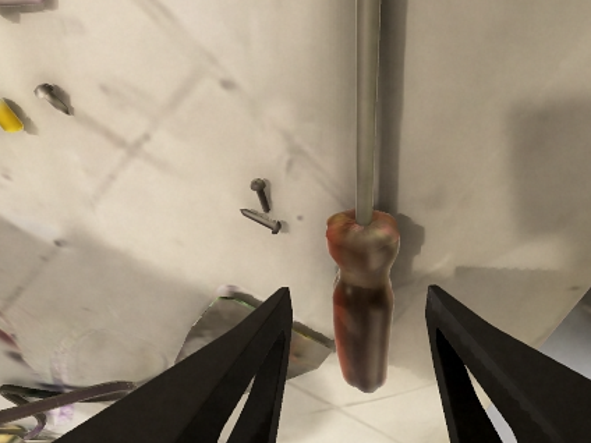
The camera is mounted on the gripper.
dist the red screwdriver at 354,300 to point 534,369 in centimetres? Reply in plain English.

The direct distance between the red screwdriver at 354,300 and point 534,369 works out to 7cm.

camera to point 354,230 distance pls
Use centimetres. Reply in plain English.

Measured from the camera, point 354,230 is 10cm away.

Is point 534,369 more than 10cm from where the picture was taken? Yes or no?

No.

Determine whether the red screwdriver at 354,300 is positioned farther from the camera than point 266,348. Yes or no?

Yes.

Depth-wise, point 473,355 or point 576,421: which comes first? Reply in plain English.

Of point 473,355 and point 576,421, the camera is closer to point 576,421.

Estimate the distance between the camera and point 42,0. Use centimetres. Reply in plain English.

Point 42,0 is at a depth of 10cm.

Camera-to-point 273,386 range in centimetres? Reply in plain English.

Point 273,386 is at a depth of 10cm.

